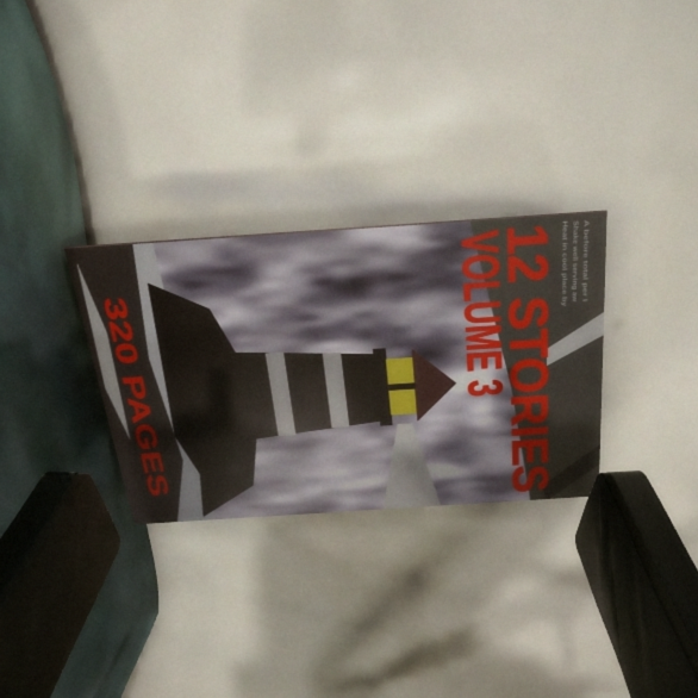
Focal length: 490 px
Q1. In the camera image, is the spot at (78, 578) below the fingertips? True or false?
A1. true

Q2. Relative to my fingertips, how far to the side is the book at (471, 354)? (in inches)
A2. right by 1.4 in

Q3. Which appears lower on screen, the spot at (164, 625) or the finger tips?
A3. the spot at (164, 625)

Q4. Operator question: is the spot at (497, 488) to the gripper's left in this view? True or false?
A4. false

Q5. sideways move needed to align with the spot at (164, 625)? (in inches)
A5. left by 3.8 in

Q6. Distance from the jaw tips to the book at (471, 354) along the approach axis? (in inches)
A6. 2.4 in

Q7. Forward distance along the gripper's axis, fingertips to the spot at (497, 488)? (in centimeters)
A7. 4.6 cm

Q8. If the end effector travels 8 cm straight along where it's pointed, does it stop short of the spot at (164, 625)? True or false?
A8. false

